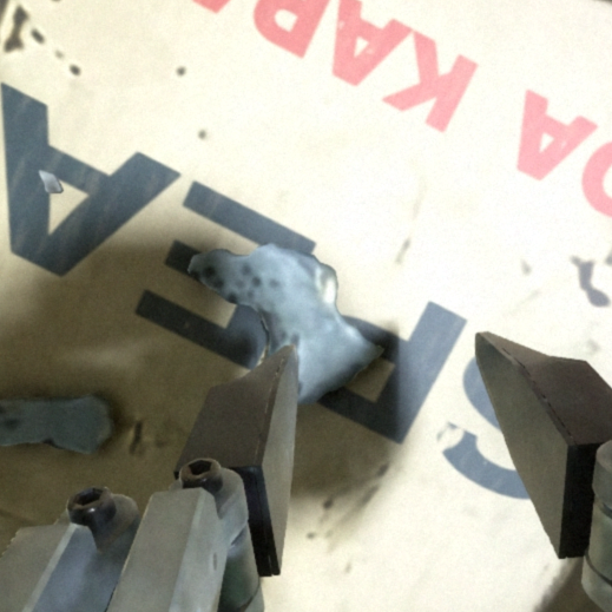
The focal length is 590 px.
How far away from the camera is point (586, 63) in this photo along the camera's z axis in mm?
179

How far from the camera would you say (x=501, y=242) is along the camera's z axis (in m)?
0.18

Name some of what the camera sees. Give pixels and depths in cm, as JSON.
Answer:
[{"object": "flat elongated chunk", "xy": [13, 426], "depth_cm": 19.4}]

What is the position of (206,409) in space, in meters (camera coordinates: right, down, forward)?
(-0.016, 0.017, 0.098)

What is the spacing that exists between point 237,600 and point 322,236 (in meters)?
0.13

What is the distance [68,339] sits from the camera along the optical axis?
0.20 metres

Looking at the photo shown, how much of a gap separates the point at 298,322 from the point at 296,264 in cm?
1.8

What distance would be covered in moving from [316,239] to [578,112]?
8.9cm

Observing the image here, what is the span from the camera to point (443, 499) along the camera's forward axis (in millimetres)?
192

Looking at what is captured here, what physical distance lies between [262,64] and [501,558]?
0.587ft

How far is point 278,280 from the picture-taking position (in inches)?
7.28

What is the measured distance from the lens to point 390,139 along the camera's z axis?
18.5cm

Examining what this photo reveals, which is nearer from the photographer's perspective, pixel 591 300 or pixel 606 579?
pixel 606 579

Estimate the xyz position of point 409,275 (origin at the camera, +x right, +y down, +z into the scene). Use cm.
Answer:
(3.4, -1.0, 18.8)

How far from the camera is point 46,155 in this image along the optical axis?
0.638 ft

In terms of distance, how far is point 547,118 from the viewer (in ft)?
0.59
